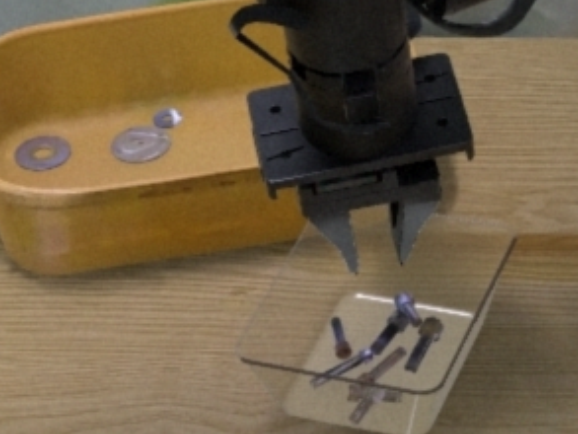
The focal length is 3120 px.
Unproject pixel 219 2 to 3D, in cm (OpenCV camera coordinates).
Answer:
(-3.9, -12.0, 175.1)

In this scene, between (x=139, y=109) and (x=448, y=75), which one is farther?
(x=139, y=109)

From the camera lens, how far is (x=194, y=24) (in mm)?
1755

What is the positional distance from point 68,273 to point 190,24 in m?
0.176

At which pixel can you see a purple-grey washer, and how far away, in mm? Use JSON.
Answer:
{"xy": [56, 143], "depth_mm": 1754}

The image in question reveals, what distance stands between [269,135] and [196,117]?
0.908ft

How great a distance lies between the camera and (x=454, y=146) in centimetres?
147.3

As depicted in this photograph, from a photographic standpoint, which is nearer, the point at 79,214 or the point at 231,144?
the point at 79,214

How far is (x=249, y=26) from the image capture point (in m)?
1.760

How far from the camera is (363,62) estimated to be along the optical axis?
4.689 feet

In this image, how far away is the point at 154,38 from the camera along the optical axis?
175.6 cm

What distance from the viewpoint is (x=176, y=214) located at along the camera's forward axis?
164.3cm

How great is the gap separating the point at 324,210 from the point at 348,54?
95 mm

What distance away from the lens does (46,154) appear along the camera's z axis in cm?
175.0

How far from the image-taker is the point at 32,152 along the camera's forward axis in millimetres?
1749

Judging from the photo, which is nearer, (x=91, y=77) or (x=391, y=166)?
(x=391, y=166)

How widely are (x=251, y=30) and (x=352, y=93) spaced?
12.87 inches

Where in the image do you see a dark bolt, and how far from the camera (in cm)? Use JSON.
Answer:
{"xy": [433, 328], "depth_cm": 158.8}

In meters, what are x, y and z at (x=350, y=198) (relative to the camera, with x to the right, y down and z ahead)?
(0.029, -0.009, 1.483)
